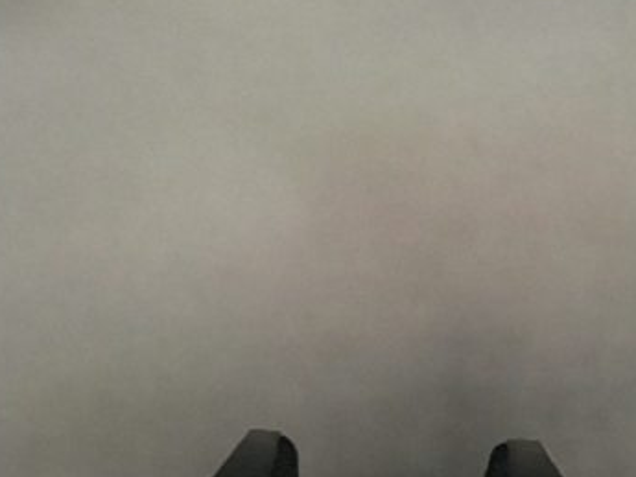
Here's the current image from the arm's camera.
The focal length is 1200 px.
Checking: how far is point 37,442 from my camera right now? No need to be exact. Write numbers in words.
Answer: eighteen centimetres
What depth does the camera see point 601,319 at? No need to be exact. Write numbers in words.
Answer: twenty-one centimetres
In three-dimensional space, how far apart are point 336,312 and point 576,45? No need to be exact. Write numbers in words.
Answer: six centimetres
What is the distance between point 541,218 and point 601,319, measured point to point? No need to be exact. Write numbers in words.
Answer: two centimetres
